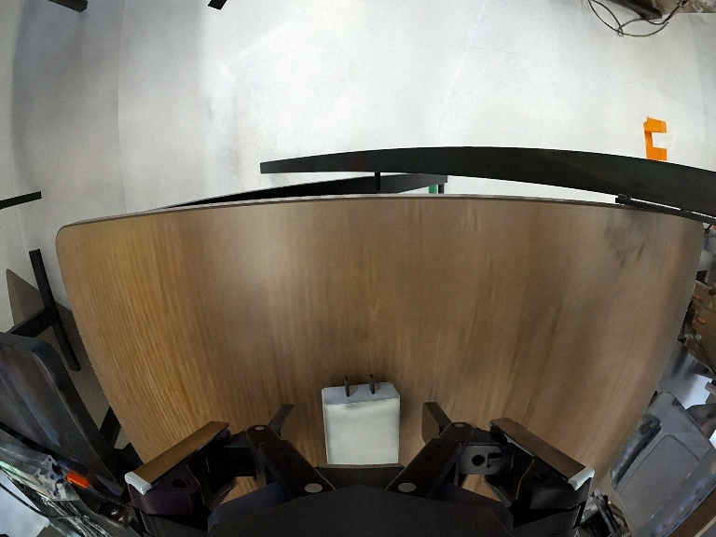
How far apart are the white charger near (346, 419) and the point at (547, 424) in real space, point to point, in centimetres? 15.1
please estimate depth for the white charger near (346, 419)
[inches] 5.6
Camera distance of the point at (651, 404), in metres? 0.660
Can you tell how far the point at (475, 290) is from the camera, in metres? 0.150
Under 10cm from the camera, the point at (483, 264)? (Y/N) N.
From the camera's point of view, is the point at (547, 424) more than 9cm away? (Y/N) Y.
